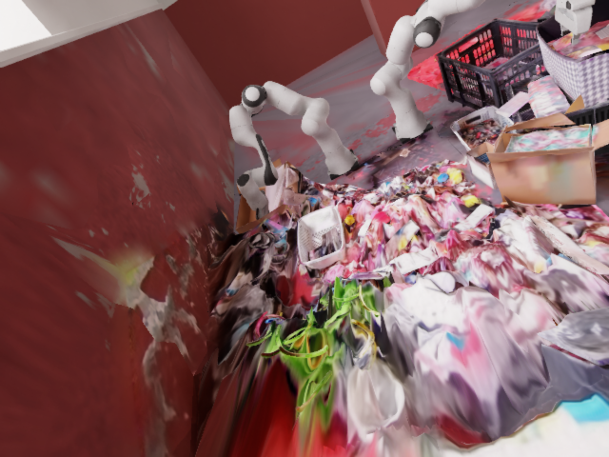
Say the depth of point (x=593, y=226). Measure in m. Return JSON.
=> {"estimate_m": 1.106}
Quick one: depth of point (x=370, y=336)? Measure in m. Return JSON.
=> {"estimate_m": 0.954}
The white plastic basket @ (x=325, y=213) farther than point (x=374, y=428) by? Measure in m. Return JSON.
=> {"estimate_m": 0.923}
